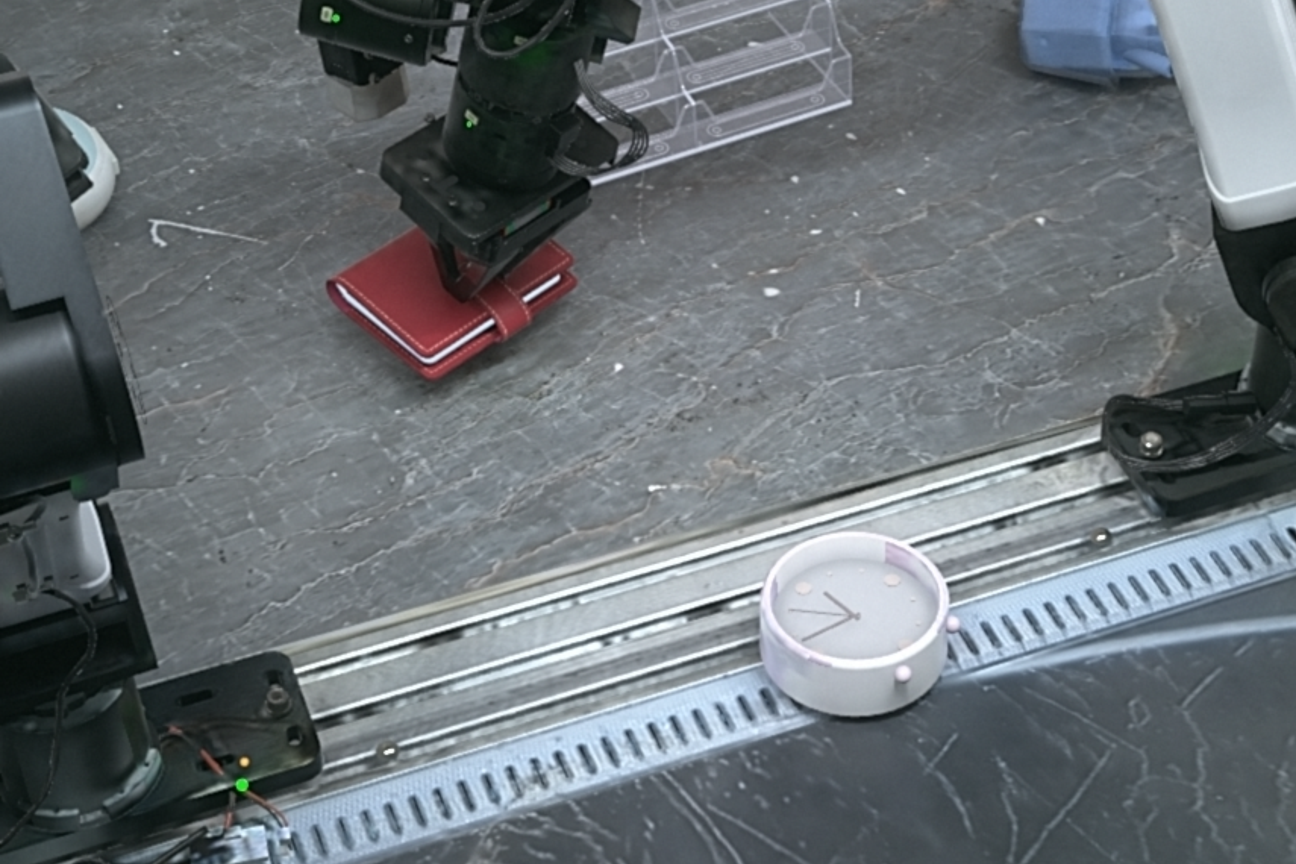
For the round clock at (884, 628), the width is 8.9 cm.
